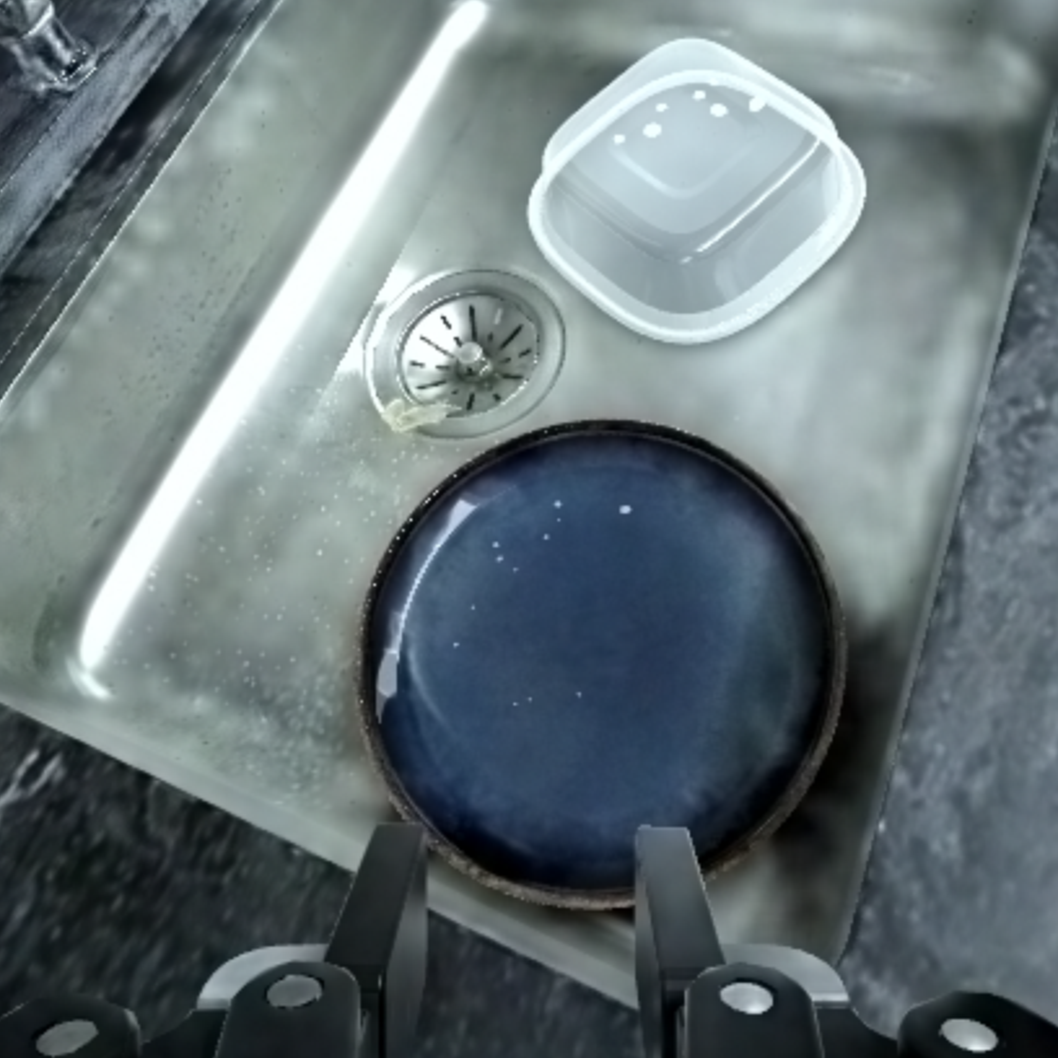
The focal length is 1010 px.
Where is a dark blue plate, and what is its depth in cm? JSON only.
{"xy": [579, 688], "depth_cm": 46.3}
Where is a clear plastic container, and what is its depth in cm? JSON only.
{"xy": [758, 182], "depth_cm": 53.3}
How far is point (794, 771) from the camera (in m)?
0.421
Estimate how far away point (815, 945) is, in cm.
39.7
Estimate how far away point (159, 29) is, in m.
0.523
